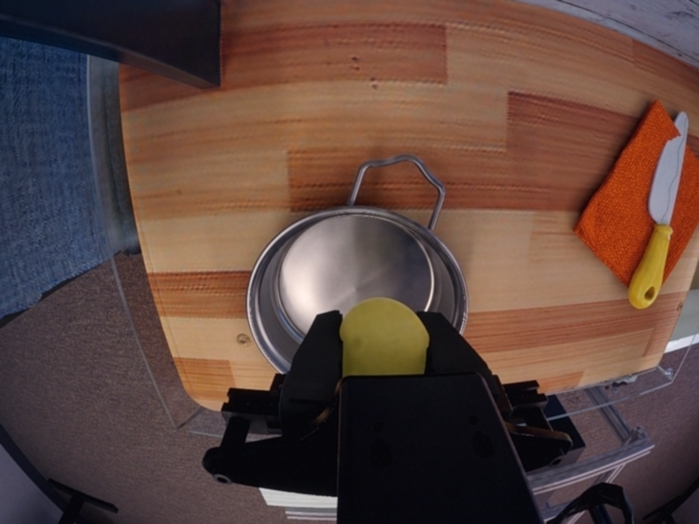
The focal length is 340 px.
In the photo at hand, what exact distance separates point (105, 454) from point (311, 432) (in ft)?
5.740

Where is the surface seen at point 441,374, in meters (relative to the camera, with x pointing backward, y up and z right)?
(-0.062, -0.022, 0.018)

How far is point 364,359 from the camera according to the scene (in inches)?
4.06

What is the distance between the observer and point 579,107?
0.134 meters

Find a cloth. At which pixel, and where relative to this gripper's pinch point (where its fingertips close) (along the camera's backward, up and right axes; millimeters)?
(623, 195), offset (-12, 67, 140)

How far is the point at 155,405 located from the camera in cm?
93.5

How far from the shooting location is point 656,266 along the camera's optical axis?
0.148m

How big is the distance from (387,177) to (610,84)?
13.7 centimetres

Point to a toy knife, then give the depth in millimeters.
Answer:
(659,239), 145 millimeters

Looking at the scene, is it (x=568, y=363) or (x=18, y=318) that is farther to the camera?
(x=18, y=318)

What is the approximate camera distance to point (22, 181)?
10.4 centimetres

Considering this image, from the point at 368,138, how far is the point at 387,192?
1.02 inches

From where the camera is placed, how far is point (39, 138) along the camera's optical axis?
111 millimetres

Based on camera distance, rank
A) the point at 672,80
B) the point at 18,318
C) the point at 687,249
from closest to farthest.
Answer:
the point at 672,80 → the point at 687,249 → the point at 18,318

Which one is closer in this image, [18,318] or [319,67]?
[319,67]

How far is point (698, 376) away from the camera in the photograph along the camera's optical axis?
979 millimetres

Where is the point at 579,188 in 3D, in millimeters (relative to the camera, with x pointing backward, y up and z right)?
(-151, 39, 123)

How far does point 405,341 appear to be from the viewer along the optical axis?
0.337 feet

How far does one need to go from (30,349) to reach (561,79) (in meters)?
1.595
